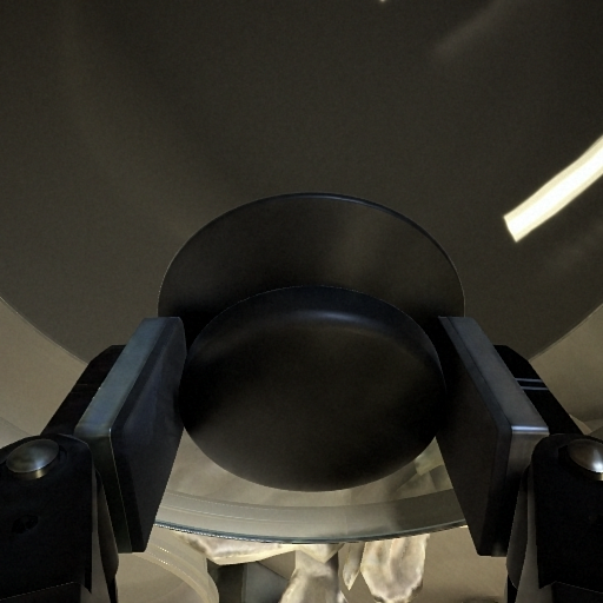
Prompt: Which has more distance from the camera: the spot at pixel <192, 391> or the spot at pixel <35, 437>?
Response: the spot at pixel <192, 391>

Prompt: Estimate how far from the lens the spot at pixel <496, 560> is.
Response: 54.4cm

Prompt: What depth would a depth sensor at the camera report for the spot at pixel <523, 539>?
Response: 6.5cm

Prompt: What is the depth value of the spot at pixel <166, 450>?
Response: 8.8cm

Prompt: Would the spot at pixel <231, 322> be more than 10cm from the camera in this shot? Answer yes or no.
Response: no

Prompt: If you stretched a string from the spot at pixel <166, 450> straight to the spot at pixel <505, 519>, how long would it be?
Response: 5.2cm

